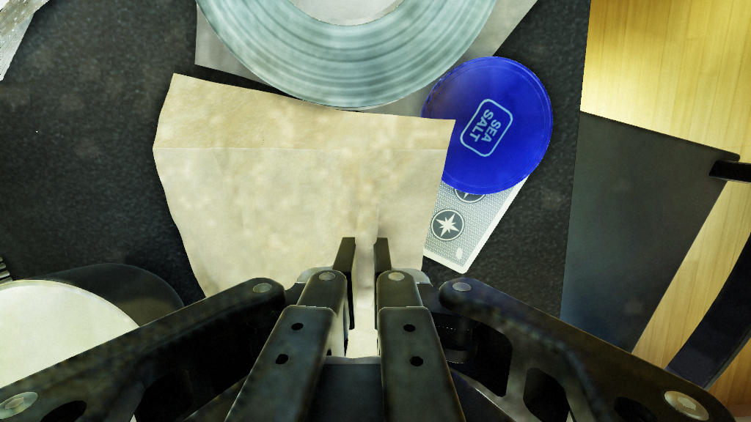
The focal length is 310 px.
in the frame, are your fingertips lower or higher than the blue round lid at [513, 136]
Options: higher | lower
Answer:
lower
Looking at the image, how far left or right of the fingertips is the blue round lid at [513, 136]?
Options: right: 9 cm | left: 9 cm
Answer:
right: 9 cm
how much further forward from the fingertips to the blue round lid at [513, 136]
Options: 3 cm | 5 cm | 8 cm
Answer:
8 cm
